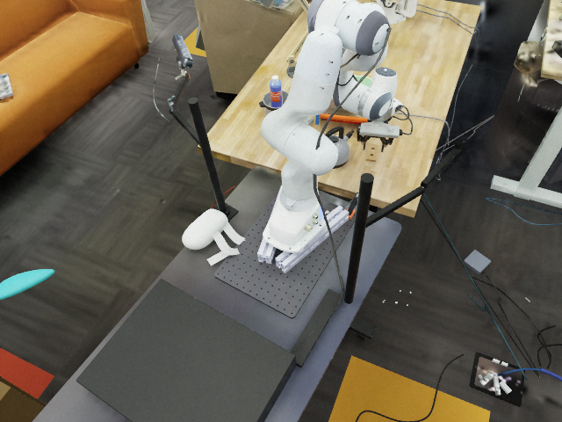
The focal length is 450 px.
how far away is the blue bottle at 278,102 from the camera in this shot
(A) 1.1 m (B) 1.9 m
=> (B)
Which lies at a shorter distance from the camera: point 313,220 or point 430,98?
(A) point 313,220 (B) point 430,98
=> (A)
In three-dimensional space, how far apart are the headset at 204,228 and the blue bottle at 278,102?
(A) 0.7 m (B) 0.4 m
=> (A)
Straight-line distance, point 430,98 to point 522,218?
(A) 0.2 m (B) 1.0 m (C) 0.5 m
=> (B)
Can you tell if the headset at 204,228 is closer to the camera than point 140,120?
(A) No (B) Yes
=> (B)
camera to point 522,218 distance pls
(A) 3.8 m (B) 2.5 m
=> (B)
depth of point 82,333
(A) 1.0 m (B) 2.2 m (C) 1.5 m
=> (B)
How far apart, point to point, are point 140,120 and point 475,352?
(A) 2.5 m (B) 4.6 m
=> (A)
